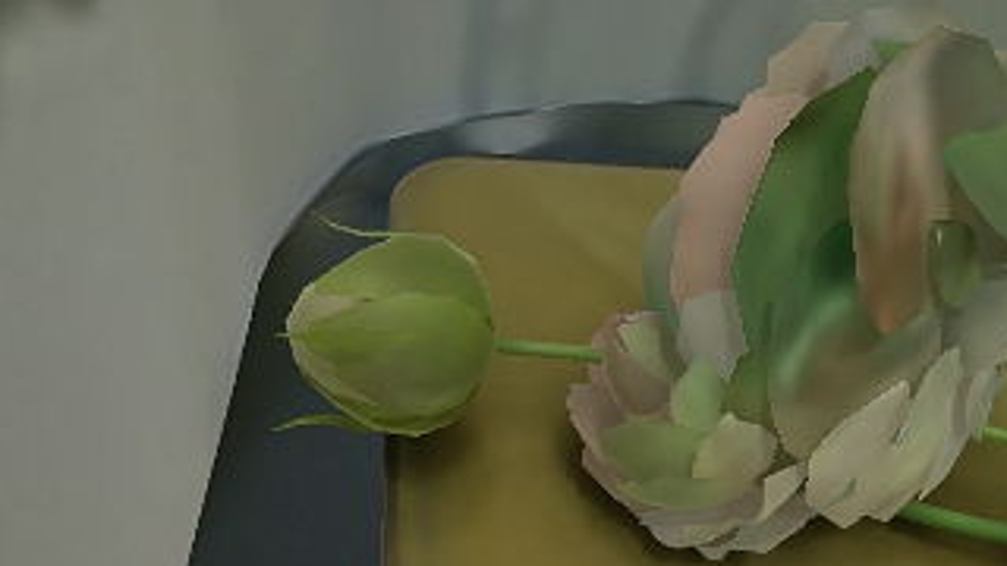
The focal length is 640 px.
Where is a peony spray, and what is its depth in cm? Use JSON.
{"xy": [747, 407], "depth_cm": 7.7}
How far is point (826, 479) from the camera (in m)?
0.080
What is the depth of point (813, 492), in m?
0.082
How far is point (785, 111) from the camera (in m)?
0.073
